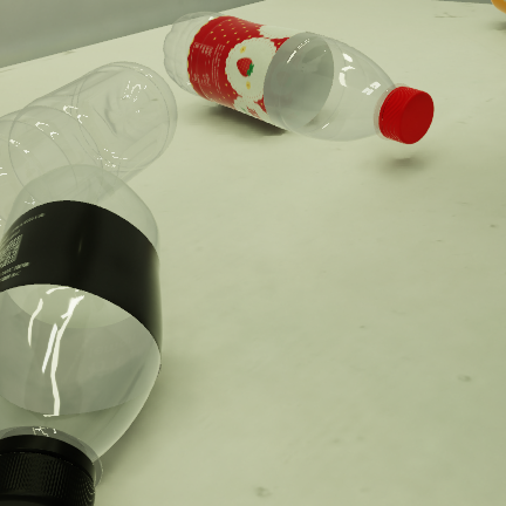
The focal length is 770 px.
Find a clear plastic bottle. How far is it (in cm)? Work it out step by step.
Location: (212, 61)
Opposite edges: (266, 121), (297, 30)
Size in pixels = √((297 − 266)² + (121 − 30)²) = 96 px
Physical size ≈ 6.2 cm
Distance from the camera = focal length × physical size / size in pixels = 770 × 6.2 / 96 = 49.7 cm
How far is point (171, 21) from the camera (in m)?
0.956
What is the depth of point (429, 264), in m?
0.353
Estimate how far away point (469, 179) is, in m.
0.441
